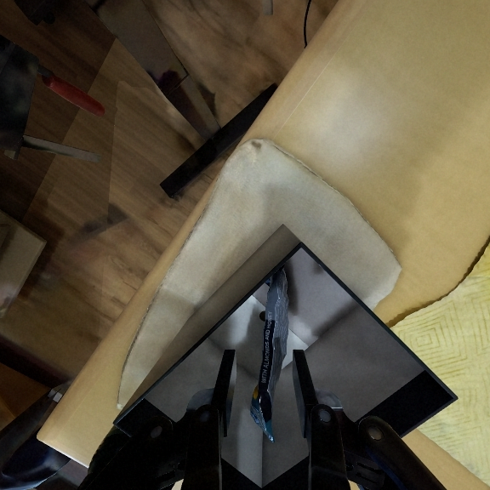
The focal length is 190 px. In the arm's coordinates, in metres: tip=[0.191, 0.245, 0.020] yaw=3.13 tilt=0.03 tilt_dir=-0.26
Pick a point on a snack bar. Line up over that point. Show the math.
Snack bar: pixel (278, 346)
Spot straight below the gripper: (264, 331)
Gap right in the picture ≈ 0.011 m
Gap up in the picture ≈ -0.012 m
Picture right, in the arm's axes = (cos(yaw), sin(yaw)) = (cos(3.13), sin(3.13)) = (-1.000, 0.012)
Picture up, in the arm's axes = (-sin(yaw), cos(yaw)) = (-0.012, -1.000)
Move = gap right * picture right + gap up * picture up = 0.011 * (-1.000, 0.012) + (-0.012) * (-0.012, -1.000) = (-0.011, 0.012) m
Goal = tip + move = (0.191, 0.245) + (-0.011, 0.012) = (0.180, 0.257) m
Length of the move = sqrt((-0.011)^2 + 0.012^2) = 0.016 m
Lined up before moving (within 0.02 m)? 0.016 < 0.02, so yes
